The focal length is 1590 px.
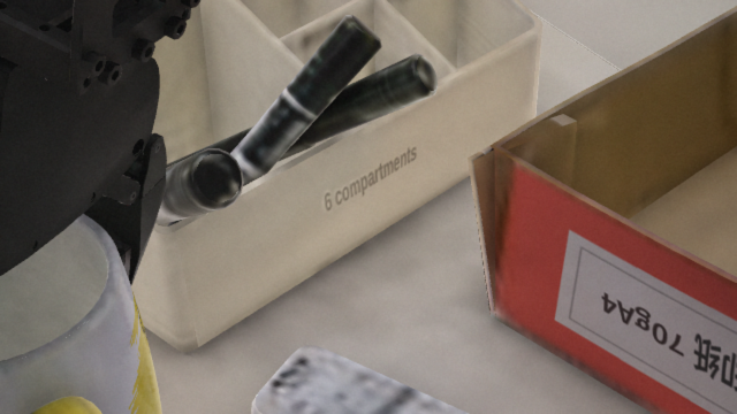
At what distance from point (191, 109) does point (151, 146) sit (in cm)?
25.9

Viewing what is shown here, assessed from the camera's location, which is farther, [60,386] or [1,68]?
[60,386]

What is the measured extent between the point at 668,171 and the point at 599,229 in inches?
5.14

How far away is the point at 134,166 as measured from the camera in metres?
0.47

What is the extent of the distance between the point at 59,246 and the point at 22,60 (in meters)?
0.14

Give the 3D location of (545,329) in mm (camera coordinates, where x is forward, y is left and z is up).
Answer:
(626, -70, -48)

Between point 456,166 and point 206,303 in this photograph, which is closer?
point 206,303

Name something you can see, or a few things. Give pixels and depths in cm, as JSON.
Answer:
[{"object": "black cylinder", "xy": [293, 112], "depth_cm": 62.1}, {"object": "black marker", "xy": [199, 188], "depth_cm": 57.0}]

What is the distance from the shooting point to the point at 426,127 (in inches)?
27.05

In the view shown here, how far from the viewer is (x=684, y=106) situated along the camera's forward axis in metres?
0.70

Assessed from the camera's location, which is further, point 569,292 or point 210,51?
point 210,51

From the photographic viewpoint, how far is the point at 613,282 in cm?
59.1

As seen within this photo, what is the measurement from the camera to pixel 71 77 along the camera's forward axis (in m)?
0.35

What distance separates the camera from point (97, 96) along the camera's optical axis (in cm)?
40.2

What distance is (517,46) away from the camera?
71.2 centimetres

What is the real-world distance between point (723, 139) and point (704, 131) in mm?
18

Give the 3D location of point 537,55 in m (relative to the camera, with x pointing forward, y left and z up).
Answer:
(0.727, -0.077, 0.069)

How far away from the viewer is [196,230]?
0.61 m
